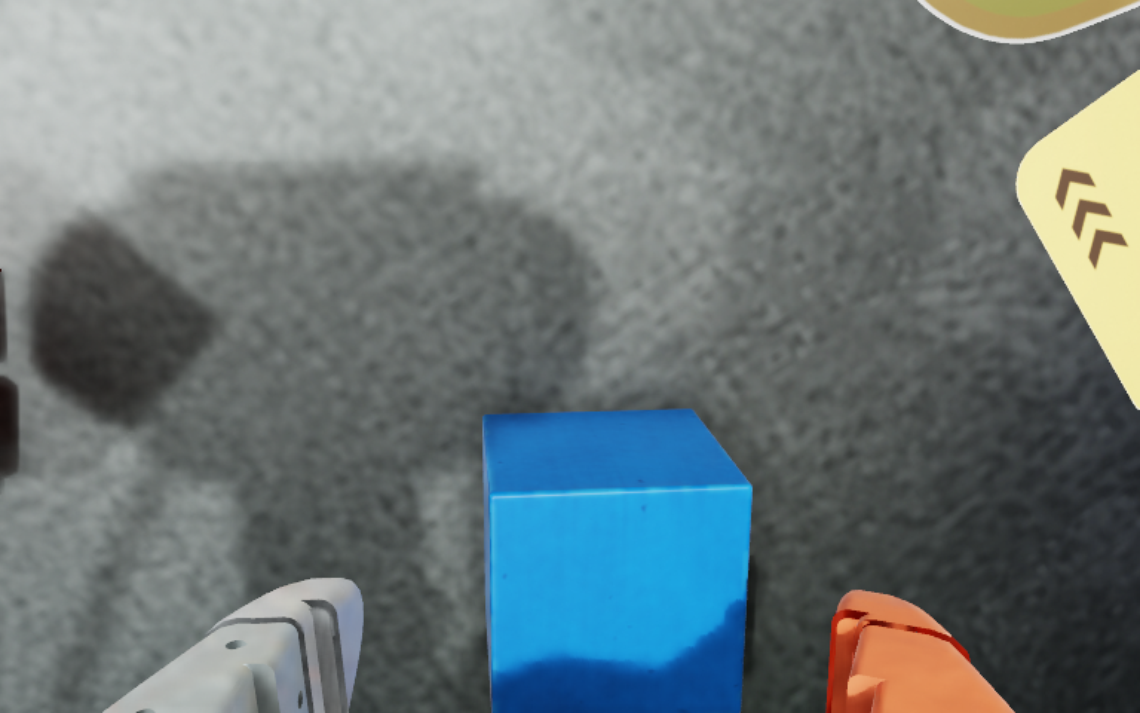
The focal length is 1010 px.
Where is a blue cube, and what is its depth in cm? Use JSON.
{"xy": [591, 547], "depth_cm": 11.2}
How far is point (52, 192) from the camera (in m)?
0.125
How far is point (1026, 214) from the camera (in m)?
0.139
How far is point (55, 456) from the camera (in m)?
0.133
